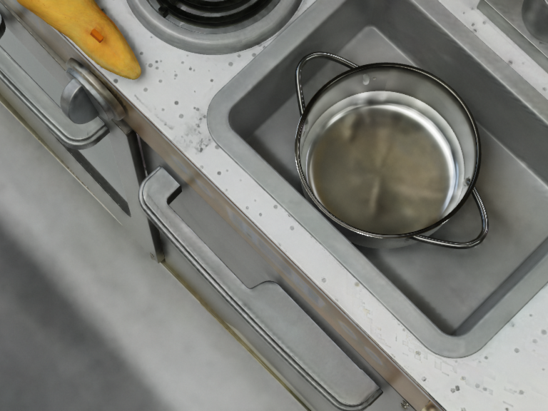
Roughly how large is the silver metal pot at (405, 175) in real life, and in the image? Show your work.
Actual span ≈ 13.2 cm
Opposite edges: (294, 150), (481, 150)
Span in the image = 481 - 294 = 187 px
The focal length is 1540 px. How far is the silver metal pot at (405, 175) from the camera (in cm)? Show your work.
Depth = focal length · actual span / span in the image = 1540 · 13.2 / 187 = 108.7 cm
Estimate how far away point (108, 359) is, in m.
1.61
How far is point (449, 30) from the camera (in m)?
1.08
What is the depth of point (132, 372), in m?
1.60
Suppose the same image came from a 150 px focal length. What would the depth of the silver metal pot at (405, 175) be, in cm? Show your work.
Depth = focal length · actual span / span in the image = 150 · 13.2 / 187 = 10.6 cm
